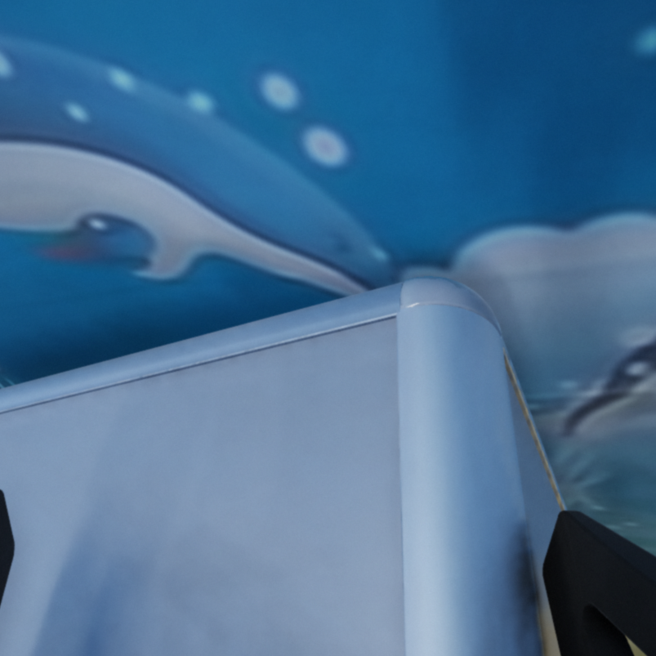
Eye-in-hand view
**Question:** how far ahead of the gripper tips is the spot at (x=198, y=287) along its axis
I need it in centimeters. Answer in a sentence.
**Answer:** The forward offset of the spot at (x=198, y=287) from the gripper's fingertips along the gripper's axis is 10.2 cm.

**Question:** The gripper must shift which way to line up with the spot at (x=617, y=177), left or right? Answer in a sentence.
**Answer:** With the gripper as reference, the spot at (x=617, y=177) sits to the right.

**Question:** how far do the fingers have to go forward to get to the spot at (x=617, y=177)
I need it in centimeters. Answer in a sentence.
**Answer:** Counting only the direction the gripper points, the spot at (x=617, y=177) is ahead of the jaw tips by 4.7 cm.

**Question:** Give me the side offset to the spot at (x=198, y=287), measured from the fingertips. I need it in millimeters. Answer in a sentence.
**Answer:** Measured sideways from the fingers, the position of the spot at (x=198, y=287) is 24 mm to the left.

